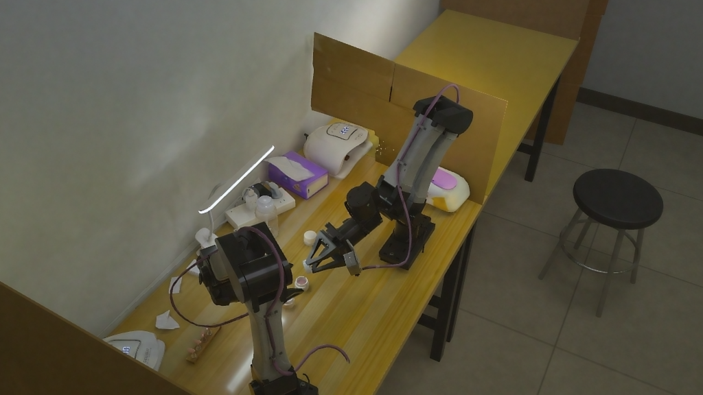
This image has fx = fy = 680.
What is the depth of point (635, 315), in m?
2.644
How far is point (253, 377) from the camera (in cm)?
130.2
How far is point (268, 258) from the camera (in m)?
1.147
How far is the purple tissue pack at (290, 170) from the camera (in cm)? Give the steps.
True size: about 17.9 cm
Endpoints: (268, 158), (322, 188)
Size in the image = sqrt((322 - 268)^2 + (188 - 158)^2) = 62 px
Depth = focal length * true size / size in the image = 680 * 17.9 / 62 = 196.3 cm
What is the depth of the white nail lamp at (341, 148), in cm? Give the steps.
True size: about 15.9 cm
Endpoints: (318, 128), (356, 162)
Size in the image = sqrt((356 - 318)^2 + (162 - 128)^2) = 51 px
Depth = focal length * true size / size in the image = 680 * 15.9 / 51 = 212.0 cm
